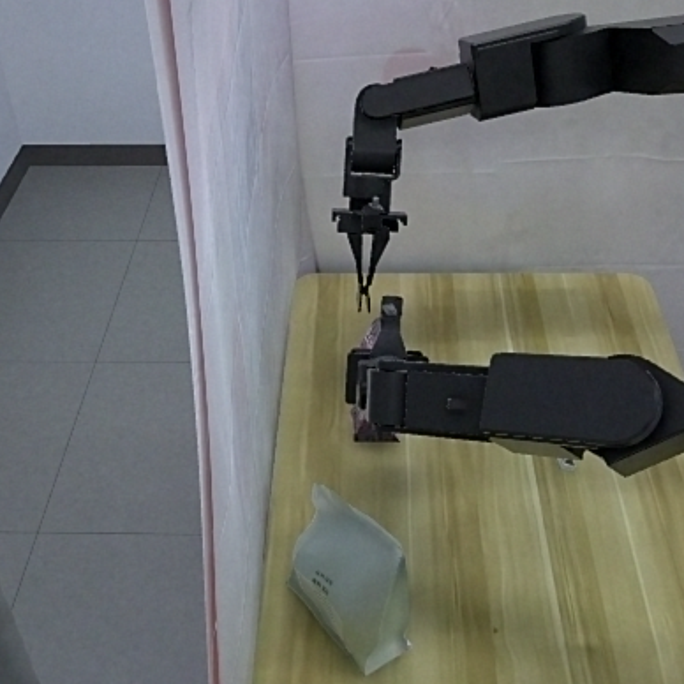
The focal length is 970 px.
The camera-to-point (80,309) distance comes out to 2.85 m.
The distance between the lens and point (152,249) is 3.08 m.
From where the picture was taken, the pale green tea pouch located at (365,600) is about 1.02 m away.
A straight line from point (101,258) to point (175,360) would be 0.59 m long.
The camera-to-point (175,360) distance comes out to 2.66 m.
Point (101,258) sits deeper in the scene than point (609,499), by 1.78 m.
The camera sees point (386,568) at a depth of 1.00 m.
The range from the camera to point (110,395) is 2.55 m.
